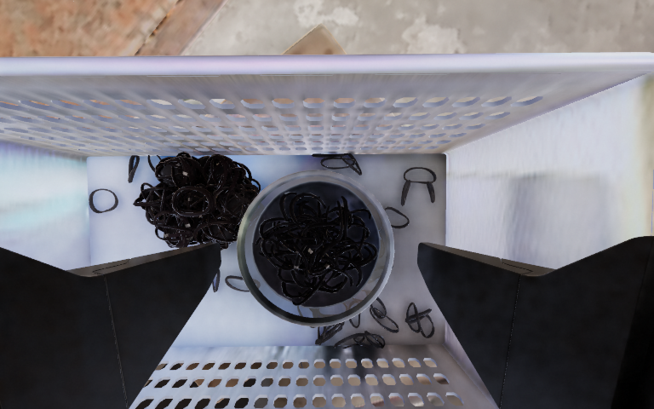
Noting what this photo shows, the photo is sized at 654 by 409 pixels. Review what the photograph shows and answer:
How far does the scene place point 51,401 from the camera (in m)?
0.048

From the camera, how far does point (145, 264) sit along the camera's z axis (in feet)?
0.225

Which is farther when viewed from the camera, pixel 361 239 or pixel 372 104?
pixel 361 239

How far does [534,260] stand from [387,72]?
105 millimetres

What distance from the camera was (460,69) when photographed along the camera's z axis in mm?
69

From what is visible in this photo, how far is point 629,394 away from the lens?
0.134 feet

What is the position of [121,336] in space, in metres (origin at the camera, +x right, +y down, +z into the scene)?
(-0.051, 0.033, 0.062)

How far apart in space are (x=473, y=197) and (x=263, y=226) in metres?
0.124

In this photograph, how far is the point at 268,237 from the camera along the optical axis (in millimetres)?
131

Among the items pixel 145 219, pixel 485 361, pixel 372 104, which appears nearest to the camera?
pixel 485 361

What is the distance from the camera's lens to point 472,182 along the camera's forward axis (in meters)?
0.151

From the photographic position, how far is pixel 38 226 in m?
0.149

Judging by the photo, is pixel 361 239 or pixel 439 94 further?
pixel 361 239

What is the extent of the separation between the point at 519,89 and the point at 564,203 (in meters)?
0.050

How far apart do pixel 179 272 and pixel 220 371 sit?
117mm

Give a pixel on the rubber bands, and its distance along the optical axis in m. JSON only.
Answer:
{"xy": [306, 265], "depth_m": 0.126}

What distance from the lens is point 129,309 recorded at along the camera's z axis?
64mm

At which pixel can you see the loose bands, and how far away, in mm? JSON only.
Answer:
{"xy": [361, 343], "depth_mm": 181}

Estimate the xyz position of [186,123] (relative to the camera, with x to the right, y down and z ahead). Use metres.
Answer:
(-0.061, -0.036, 0.109)

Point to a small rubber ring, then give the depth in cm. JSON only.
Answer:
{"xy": [192, 215], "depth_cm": 14.8}
